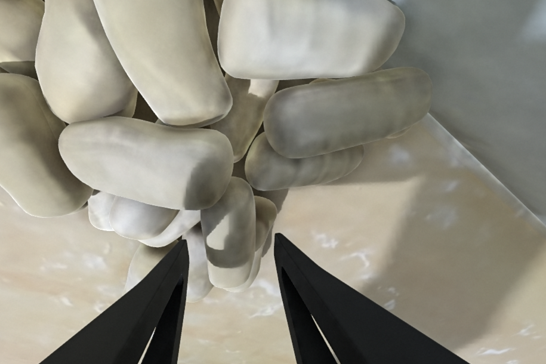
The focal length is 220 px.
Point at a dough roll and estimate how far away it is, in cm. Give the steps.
Location: (227, 259)
Endpoints: (202, 232), (255, 232)
Size in the image = 255 - 202 = 53 px
True size: about 2.7 cm
Distance from the camera = focal length * true size / size in the image = 220 * 2.7 / 53 = 11.2 cm
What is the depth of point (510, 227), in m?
0.175
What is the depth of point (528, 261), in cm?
19.5
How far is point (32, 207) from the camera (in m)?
0.085
